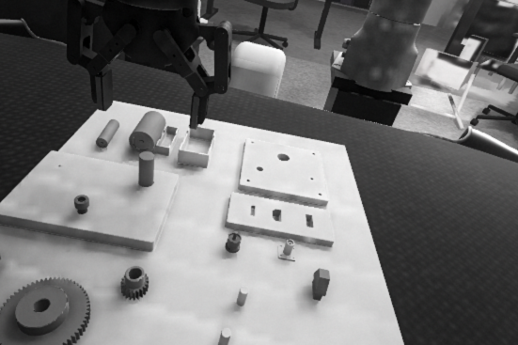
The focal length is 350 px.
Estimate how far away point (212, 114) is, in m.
0.589
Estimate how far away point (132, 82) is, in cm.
63.5
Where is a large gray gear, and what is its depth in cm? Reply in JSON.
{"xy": [23, 319], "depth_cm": 24.5}
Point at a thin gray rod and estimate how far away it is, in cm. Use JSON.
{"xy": [100, 141], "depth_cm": 44.6}
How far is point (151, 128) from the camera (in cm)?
45.3
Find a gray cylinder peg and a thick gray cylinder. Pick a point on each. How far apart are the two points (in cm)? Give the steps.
Gray cylinder peg: at (147, 172), depth: about 37.6 cm
Thick gray cylinder: at (143, 137), depth: about 44.4 cm
Gap in the image plane: about 4.6 cm
Depth gap = 44.4 - 37.6 = 6.8 cm
Straight-line distance = sqrt(gap in the image plane^2 + depth gap^2) = sqrt(4.6^2 + 6.8^2) = 8.2 cm
